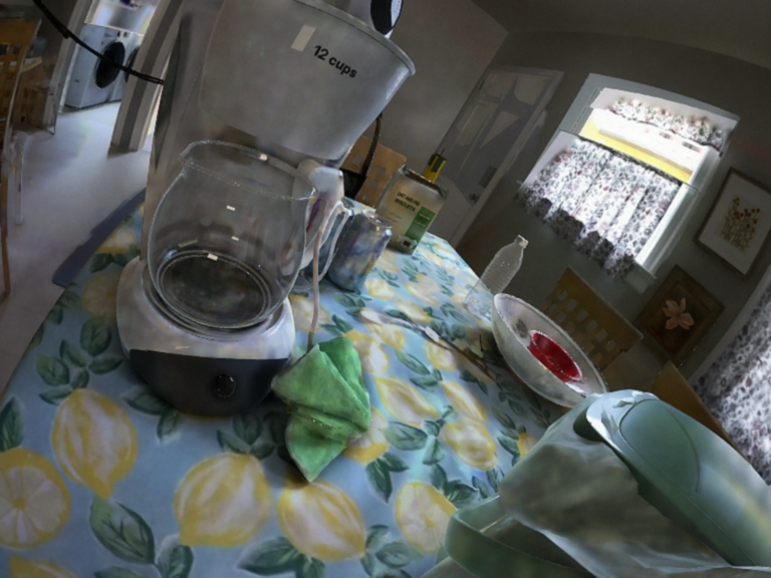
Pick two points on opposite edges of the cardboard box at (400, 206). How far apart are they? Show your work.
Actual size ≈ 13.3 cm
Endpoints: (383, 197), (430, 223)
Apparent size = √((430 − 383)² + (223 − 197)²) = 54 px
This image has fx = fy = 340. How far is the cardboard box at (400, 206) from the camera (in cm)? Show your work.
Depth = focal length × actual size / apparent size = 340 × 13.3 / 54 = 83.7 cm
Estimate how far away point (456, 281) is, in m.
0.878
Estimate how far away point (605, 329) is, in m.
1.014
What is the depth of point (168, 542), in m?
0.141
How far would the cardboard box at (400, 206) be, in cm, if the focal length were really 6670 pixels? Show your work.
Depth = focal length × actual size / apparent size = 6670 × 13.3 / 54 = 1642.8 cm
